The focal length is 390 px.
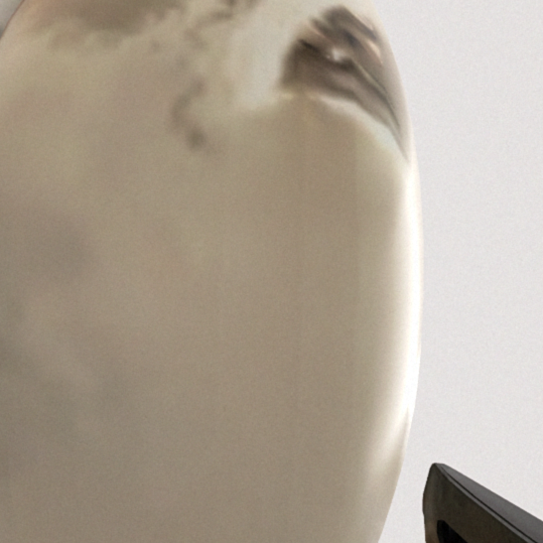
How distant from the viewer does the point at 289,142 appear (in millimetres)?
46

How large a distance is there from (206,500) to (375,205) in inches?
1.55

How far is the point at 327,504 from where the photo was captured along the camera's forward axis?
4.4cm

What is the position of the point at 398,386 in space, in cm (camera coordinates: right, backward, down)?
(1.6, -5.1, 1.5)

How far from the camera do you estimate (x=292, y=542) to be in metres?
0.043

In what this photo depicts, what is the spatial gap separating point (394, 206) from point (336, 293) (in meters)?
0.016

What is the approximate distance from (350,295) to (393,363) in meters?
0.012

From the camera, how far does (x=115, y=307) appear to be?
0.127 ft

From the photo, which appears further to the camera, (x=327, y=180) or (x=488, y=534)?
(x=488, y=534)

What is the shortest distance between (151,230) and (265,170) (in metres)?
0.014

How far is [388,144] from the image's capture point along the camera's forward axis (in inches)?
2.15

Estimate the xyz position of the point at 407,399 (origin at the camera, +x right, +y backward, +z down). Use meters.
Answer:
(0.019, -0.055, 0.018)

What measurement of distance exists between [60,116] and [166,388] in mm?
33

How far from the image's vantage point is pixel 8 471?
0.128 feet

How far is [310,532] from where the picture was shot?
0.044 m

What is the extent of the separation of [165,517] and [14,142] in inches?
1.83

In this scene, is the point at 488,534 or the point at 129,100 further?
the point at 488,534

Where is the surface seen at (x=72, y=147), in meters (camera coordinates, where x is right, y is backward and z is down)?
(-0.022, -0.043, -0.014)

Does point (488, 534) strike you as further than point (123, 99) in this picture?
Yes

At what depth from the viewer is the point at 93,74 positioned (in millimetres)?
46

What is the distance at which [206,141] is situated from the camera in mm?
44
